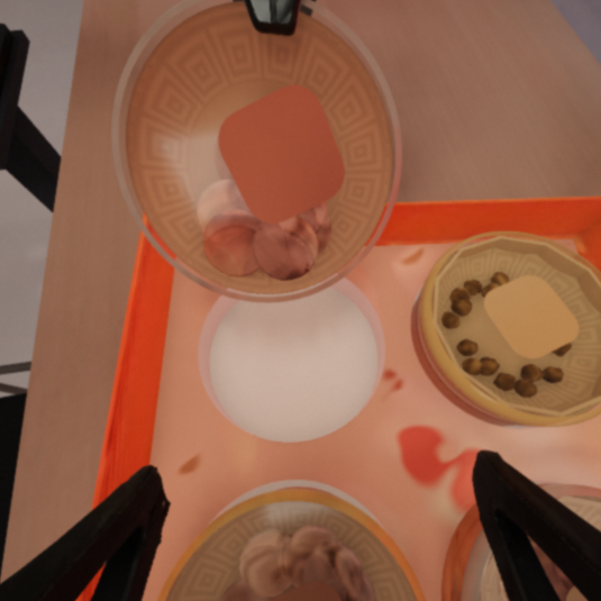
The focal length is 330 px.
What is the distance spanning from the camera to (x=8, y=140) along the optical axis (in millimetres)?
363

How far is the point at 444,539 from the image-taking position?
152 mm

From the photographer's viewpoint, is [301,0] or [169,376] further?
[169,376]

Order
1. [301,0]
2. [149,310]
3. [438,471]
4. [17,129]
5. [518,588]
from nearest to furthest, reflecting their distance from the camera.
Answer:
[518,588]
[301,0]
[438,471]
[149,310]
[17,129]

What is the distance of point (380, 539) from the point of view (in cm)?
12.9

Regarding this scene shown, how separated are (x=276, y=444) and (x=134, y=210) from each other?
131 mm

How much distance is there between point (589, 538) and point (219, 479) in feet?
0.510

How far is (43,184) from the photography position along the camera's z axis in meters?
0.469

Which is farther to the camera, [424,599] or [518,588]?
[424,599]

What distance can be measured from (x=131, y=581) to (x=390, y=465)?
0.128m

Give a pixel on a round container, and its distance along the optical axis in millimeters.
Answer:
[540,297], 173 millimeters

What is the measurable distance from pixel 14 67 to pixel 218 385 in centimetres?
44.8

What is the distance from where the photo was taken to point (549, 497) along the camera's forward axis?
0.224 ft

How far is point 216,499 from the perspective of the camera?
164 mm

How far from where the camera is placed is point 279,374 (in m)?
0.214

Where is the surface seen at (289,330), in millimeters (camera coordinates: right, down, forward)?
(-7, 22, 227)

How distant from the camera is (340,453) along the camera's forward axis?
171 millimetres

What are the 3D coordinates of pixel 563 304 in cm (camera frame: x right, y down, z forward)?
(14.3, 0.3, 17.1)
